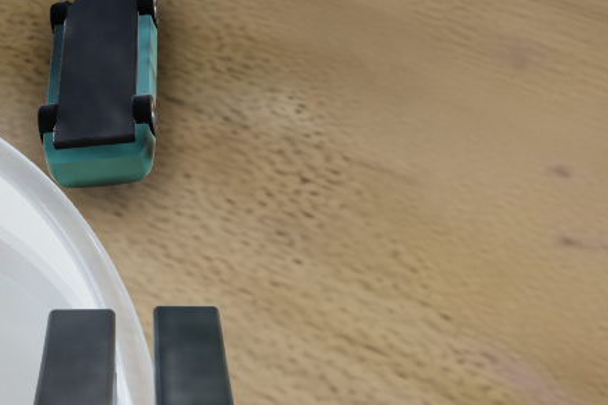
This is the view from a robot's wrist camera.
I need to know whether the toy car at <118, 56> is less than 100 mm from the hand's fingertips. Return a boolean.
false
